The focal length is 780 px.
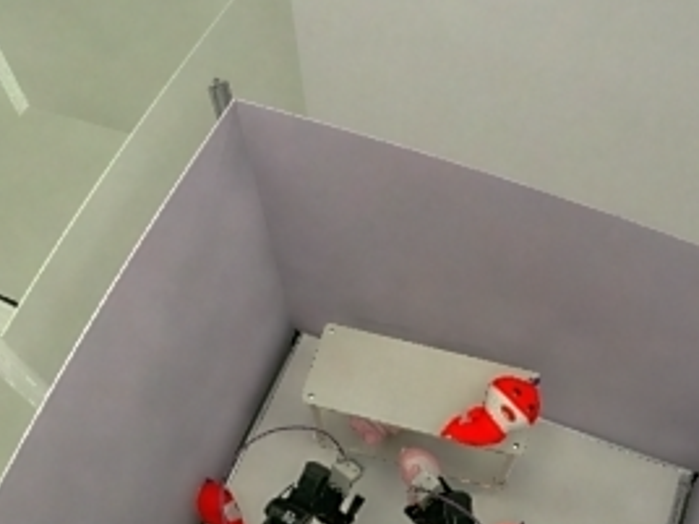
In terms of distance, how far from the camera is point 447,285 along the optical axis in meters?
1.654

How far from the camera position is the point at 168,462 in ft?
5.394

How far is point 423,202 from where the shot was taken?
1435 mm

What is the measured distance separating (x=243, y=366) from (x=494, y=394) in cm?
65.3

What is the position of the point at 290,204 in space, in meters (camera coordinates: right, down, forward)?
(-0.123, -0.121, 1.640)

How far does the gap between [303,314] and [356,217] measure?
581mm

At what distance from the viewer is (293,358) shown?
7.022ft

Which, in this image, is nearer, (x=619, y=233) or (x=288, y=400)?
(x=619, y=233)

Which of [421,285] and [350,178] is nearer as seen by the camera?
[350,178]

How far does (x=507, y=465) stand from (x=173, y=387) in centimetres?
76.6

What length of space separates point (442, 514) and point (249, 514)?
0.597m

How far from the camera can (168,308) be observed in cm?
142.6

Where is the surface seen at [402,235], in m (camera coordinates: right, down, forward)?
(0.107, -0.052, 1.563)

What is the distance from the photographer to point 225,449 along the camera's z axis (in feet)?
6.509

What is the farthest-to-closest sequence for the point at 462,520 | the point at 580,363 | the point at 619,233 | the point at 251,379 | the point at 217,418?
the point at 251,379
the point at 217,418
the point at 580,363
the point at 462,520
the point at 619,233

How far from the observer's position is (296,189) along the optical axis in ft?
5.184

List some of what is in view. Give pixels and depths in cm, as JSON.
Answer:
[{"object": "red stuffed toy", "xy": [517, 402], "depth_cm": 157.5}]

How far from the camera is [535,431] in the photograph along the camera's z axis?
199.2 centimetres
